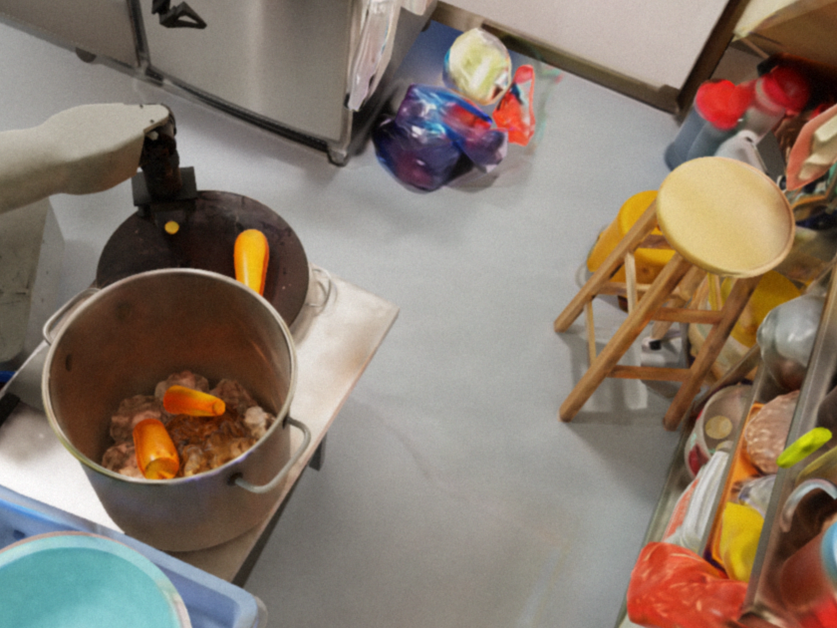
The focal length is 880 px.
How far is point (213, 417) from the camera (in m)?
1.327
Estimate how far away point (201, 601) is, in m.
1.158
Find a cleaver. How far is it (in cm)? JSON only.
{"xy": [31, 381], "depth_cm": 140.9}
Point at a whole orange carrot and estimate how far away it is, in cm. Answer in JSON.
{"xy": [249, 243], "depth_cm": 146.9}
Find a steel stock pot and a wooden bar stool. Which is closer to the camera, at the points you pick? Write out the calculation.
Steel stock pot: at (110, 333), depth ≈ 123.1 cm
Wooden bar stool: at (711, 200), depth ≈ 174.1 cm
Comparison: 123.1 < 174.1
Closer: steel stock pot
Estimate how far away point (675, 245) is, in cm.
170.1
